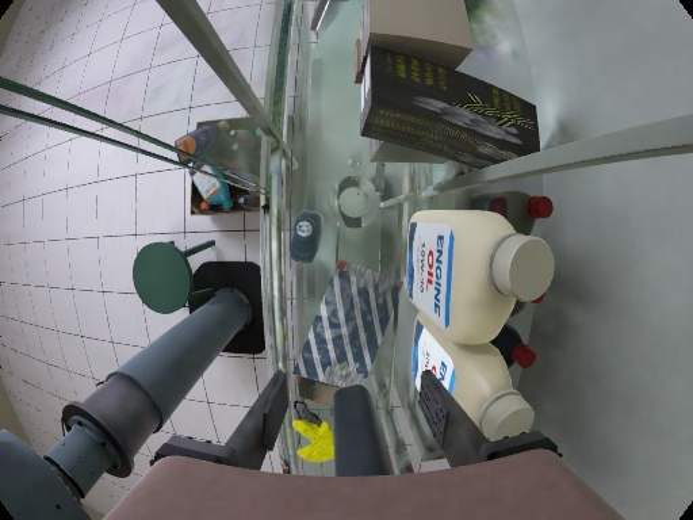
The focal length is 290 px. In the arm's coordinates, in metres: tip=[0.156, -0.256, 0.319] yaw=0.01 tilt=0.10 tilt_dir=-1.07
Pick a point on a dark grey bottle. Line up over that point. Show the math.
Dark grey bottle: pixel (353, 431)
Spot straight below the gripper: (341, 297)
Error right in the picture ~ 0.010 m
Error up in the picture ~ -0.135 m
Picture right, in the arm's axes = (cos(yaw), sin(yaw)) = (cos(0.01), sin(0.01)) = (1.000, 0.010)
Picture up, in the arm's axes = (-sin(yaw), cos(yaw)) = (-0.010, 1.000)
Move = error right * picture right + error up * picture up = 0.010 * (1.000, 0.010) + (-0.135) * (-0.010, 1.000) = (0.011, -0.135) m
Goal = tip + move = (0.156, -0.256) + (0.011, -0.135) = (0.167, -0.391) m
Distance to move = sqrt(0.011**2 + (-0.135)**2) = 0.135 m
Already lined up (within 0.02 m)? 0.135 >= 0.02, so no
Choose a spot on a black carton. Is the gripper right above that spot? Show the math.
Black carton: pixel (424, 144)
Spot straight below the gripper: (341, 297)
Error right in the picture ~ 0.100 m
Error up in the picture ~ 0.200 m
Picture right, in the arm's axes = (cos(yaw), sin(yaw)) = (cos(0.01), sin(0.01)) = (1.000, 0.010)
Picture up, in the arm's axes = (-sin(yaw), cos(yaw)) = (-0.010, 1.000)
Move = error right * picture right + error up * picture up = 0.100 * (1.000, 0.010) + 0.200 * (-0.010, 1.000) = (0.098, 0.201) m
Goal = tip + move = (0.156, -0.256) + (0.098, 0.201) = (0.254, -0.055) m
Distance to move = sqrt(0.098**2 + 0.201**2) = 0.224 m
Lined up (within 0.02 m)? 0.224 >= 0.02, so no
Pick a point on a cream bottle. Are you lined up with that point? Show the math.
Cream bottle: pixel (440, 240)
Spot straight below the gripper: (341, 297)
Error right in the picture ~ 0.085 m
Error up in the picture ~ 0.086 m
Picture right, in the arm's axes = (cos(yaw), sin(yaw)) = (cos(0.01), sin(0.01)) = (1.000, 0.010)
Picture up, in the arm's axes = (-sin(yaw), cos(yaw)) = (-0.010, 1.000)
Move = error right * picture right + error up * picture up = 0.085 * (1.000, 0.010) + 0.086 * (-0.010, 1.000) = (0.084, 0.087) m
Goal = tip + move = (0.156, -0.256) + (0.084, 0.087) = (0.240, -0.169) m
Distance to move = sqrt(0.084**2 + 0.087**2) = 0.121 m
Lined up (within 0.02 m)? 0.121 >= 0.02, so no
